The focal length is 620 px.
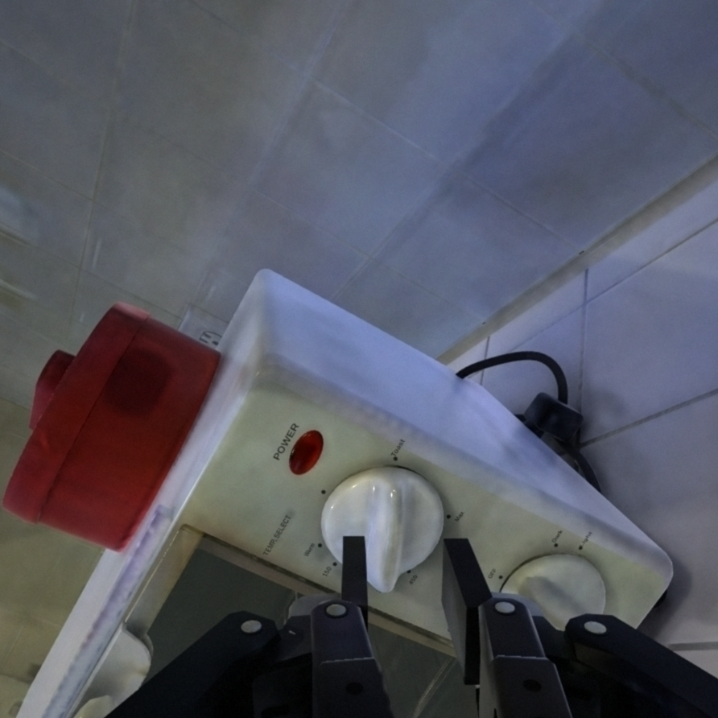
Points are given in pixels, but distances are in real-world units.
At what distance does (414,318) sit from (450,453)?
0.344m

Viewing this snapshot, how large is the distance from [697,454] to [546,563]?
111 mm

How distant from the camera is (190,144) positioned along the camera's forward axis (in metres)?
0.448

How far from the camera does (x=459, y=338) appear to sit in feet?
1.818

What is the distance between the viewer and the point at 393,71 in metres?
0.364

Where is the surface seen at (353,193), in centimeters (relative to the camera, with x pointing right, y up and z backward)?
(-0.4, 12.1, -44.8)

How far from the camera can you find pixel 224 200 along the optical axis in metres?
0.486

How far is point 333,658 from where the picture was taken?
12.4cm

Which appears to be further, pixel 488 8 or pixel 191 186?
pixel 191 186

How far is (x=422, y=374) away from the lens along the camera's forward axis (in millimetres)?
335

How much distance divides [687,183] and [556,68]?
111 millimetres

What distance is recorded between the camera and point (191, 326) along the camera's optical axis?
63.9cm

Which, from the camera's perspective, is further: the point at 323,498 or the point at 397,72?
the point at 397,72

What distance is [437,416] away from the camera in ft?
0.815

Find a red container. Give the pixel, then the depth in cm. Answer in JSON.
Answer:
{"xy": [86, 461], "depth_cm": 27.3}

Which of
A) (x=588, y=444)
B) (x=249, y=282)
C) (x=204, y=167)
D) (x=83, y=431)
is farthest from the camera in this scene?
(x=249, y=282)

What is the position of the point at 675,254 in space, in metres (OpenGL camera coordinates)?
(0.184, 0.061, -0.362)

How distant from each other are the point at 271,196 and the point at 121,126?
0.121m
